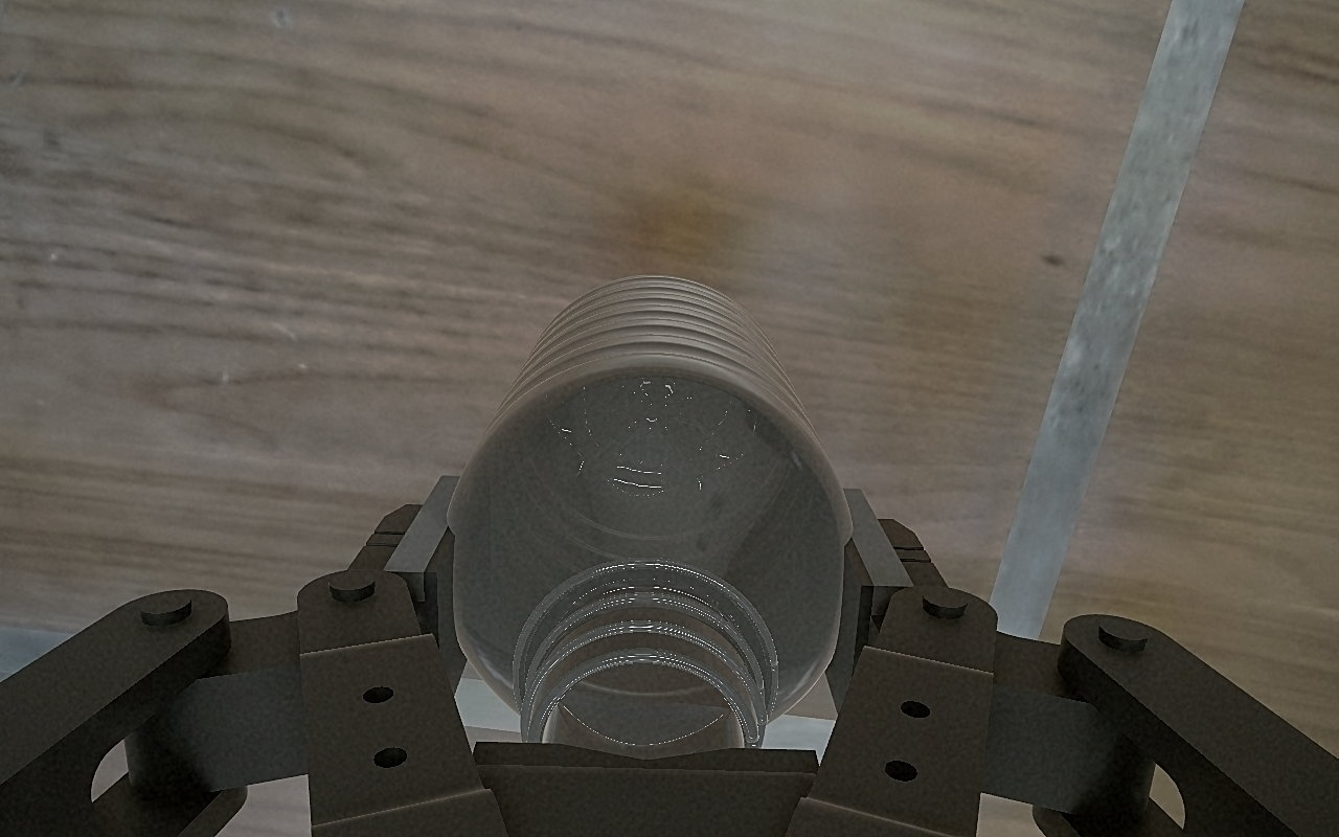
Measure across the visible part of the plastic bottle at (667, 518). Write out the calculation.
True size ≈ 5.2 cm
Edges: (455, 490), (846, 543)
Apparent size = √((846 - 455)² + (543 - 490)²) = 395 px
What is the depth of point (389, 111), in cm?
25.1
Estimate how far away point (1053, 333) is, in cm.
27.2
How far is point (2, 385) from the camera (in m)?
0.272
